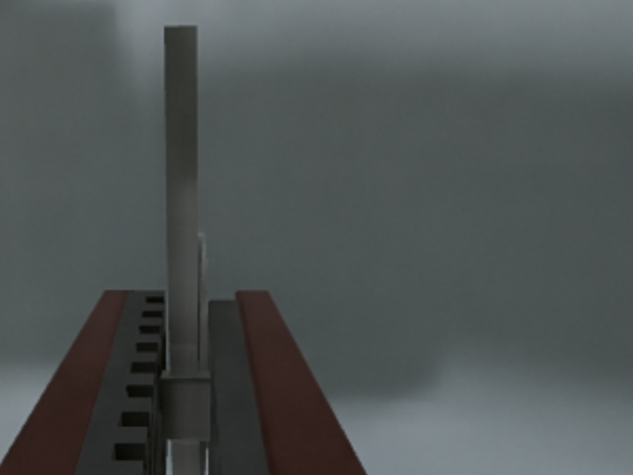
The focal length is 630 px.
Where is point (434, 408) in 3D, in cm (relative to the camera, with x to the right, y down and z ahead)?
(2.3, 3.6, 13.2)

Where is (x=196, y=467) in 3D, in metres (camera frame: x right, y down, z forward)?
(-0.012, 0.023, 0.060)

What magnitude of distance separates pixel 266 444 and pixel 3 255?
127 mm

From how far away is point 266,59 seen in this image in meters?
0.144

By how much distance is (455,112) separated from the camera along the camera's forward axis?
5.50 inches

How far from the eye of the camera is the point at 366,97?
141mm

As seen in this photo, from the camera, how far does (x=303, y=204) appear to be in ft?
0.457

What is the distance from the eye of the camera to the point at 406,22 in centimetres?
14.3

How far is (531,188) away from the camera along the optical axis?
13.7cm

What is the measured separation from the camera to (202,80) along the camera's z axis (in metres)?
0.145

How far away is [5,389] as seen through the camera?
138 mm

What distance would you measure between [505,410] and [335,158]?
2.44 inches

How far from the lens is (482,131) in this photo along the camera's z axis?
0.139m

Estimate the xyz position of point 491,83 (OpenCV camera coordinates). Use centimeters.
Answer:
(3.3, -3.0, 14.0)
